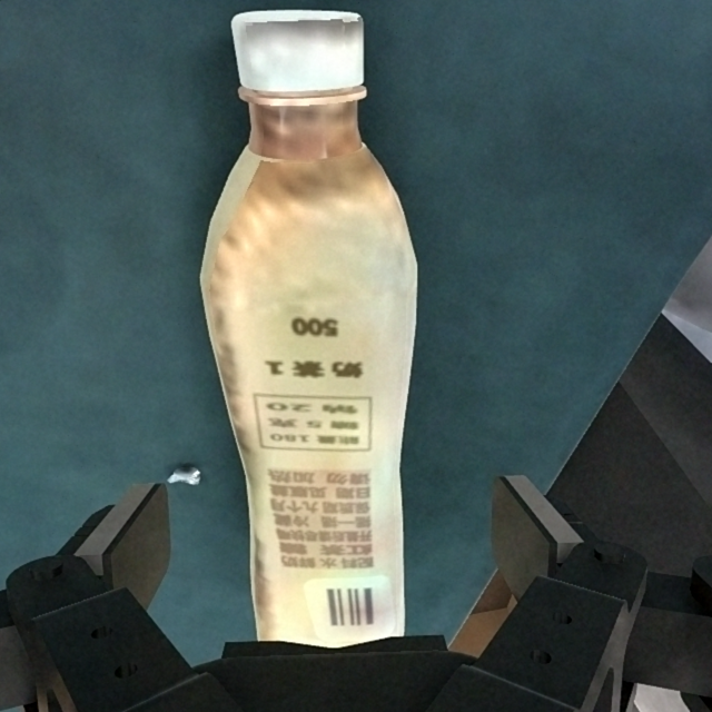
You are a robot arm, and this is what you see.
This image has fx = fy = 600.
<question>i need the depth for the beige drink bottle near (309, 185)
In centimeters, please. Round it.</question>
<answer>14 cm</answer>
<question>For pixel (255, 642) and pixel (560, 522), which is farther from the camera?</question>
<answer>pixel (560, 522)</answer>
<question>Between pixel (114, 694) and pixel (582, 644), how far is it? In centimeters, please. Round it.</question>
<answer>5 cm</answer>
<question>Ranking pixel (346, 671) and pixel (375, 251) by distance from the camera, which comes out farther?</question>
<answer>pixel (375, 251)</answer>
